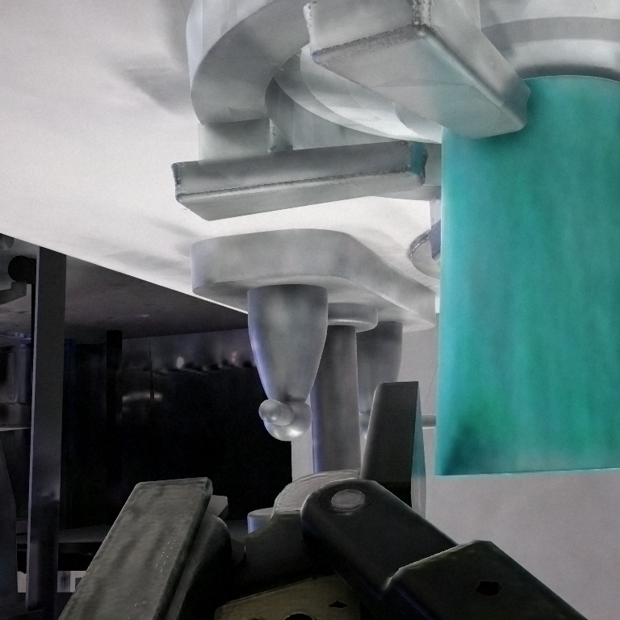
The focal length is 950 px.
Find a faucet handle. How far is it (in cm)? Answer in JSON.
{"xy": [287, 373], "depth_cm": 32.7}
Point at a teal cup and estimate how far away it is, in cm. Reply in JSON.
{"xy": [526, 389], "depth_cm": 15.4}
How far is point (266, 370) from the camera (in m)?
0.33
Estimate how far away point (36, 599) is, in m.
1.40
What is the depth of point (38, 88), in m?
0.19
